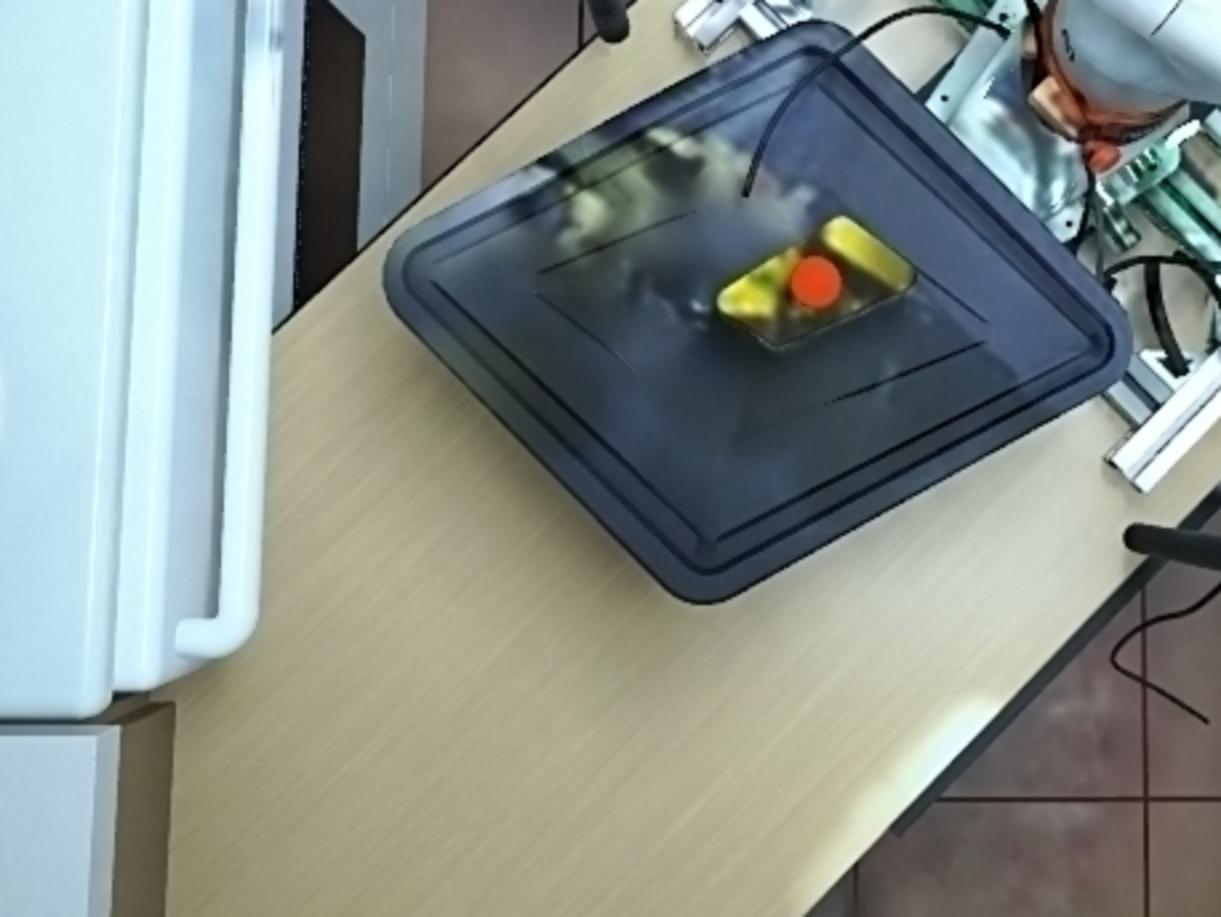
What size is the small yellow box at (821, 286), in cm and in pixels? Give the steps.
Physical span ≈ 10.2 cm
Endpoints: (746, 334), (884, 246)
Apparent span = √((884 - 746)² + (334 - 246)²) = 164 px
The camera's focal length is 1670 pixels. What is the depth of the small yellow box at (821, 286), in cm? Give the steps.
Depth = focal length · physical span / apparent span = 1670 · 10.2 / 164 = 103.9 cm
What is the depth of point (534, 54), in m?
2.018
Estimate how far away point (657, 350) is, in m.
1.089
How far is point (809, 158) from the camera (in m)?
1.104
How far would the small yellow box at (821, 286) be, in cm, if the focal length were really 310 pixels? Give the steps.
Depth = focal length · physical span / apparent span = 310 · 10.2 / 164 = 19.3 cm
